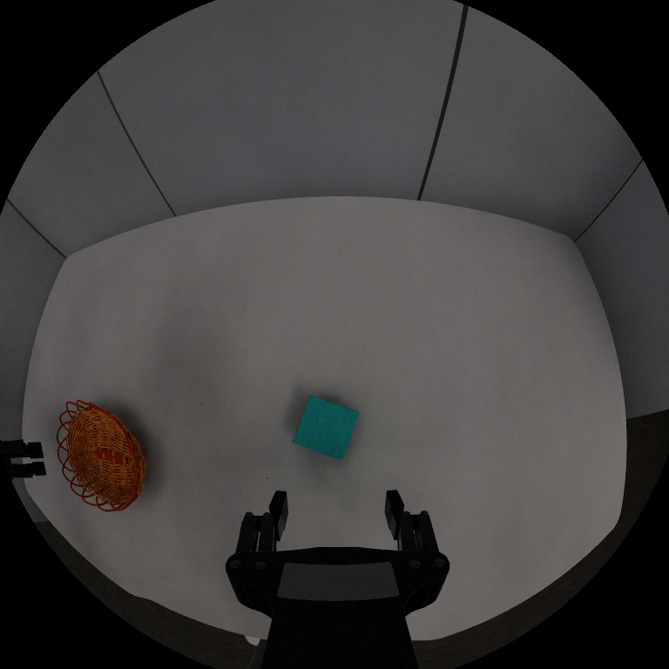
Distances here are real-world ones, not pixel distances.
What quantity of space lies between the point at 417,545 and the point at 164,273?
39.1 centimetres

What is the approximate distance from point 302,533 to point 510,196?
53.8 centimetres

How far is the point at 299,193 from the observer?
1.081ft

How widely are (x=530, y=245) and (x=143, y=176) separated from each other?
24.93 inches

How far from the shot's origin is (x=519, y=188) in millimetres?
267

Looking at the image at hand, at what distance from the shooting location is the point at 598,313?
25.0 centimetres

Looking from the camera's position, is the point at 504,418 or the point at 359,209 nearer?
the point at 504,418

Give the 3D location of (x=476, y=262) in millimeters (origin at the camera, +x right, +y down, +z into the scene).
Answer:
(187, -95, 276)

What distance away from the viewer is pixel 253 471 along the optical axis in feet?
0.638

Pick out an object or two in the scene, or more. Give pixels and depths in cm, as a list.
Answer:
- orange basket [126, 467]: 17.9 cm
- teal block [333, 432]: 17.2 cm

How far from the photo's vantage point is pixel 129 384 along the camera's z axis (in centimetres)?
22.2

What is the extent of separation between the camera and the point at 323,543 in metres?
0.168

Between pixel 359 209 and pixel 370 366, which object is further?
pixel 359 209

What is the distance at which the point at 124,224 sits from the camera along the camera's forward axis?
322 millimetres

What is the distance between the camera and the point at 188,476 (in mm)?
189

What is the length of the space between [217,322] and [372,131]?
299 millimetres

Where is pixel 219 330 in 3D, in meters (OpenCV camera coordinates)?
(-0.125, -0.004, 0.246)

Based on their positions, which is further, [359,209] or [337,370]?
[359,209]
